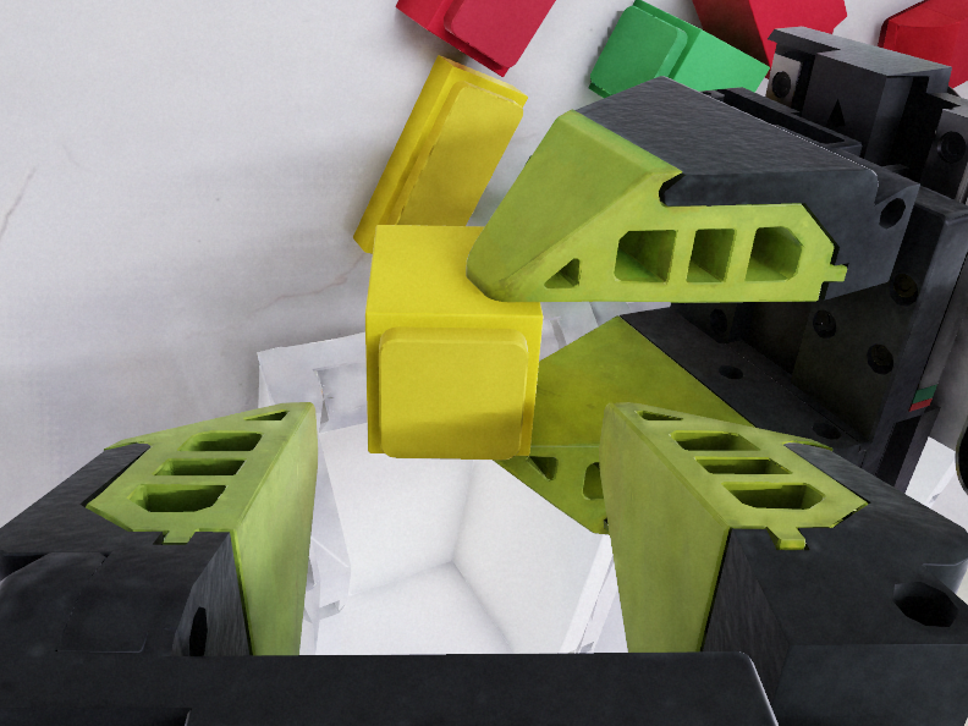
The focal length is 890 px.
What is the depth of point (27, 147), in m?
0.226
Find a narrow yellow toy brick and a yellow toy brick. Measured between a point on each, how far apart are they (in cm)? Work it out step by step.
Narrow yellow toy brick: at (441, 161), depth ≈ 27.4 cm
Yellow toy brick: at (483, 402), depth ≈ 16.3 cm
Difference in the image plane ≈ 6.6 cm
Depth difference = 27.4 - 16.3 = 11.1 cm
Distance = sqrt(difference in the image plane^2 + depth difference^2) = sqrt(6.6^2 + 11.1^2) = 12.9 cm
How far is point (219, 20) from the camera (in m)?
0.231
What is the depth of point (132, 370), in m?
0.282
